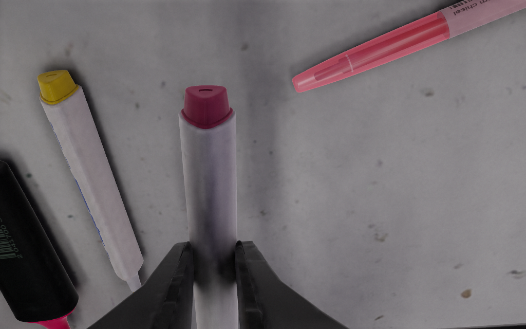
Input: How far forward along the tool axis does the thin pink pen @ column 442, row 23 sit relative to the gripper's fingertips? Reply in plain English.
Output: In the pointing direction, the distance still to close between the jaws and the thin pink pen @ column 442, row 23 is 5.8 cm.
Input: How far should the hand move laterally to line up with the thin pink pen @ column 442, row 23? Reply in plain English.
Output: Relative to the jaws, the side-to-side position of the thin pink pen @ column 442, row 23 is 7.8 cm right.
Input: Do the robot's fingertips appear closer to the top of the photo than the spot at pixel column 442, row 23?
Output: No.
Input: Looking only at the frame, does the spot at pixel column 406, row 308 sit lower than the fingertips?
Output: Yes.
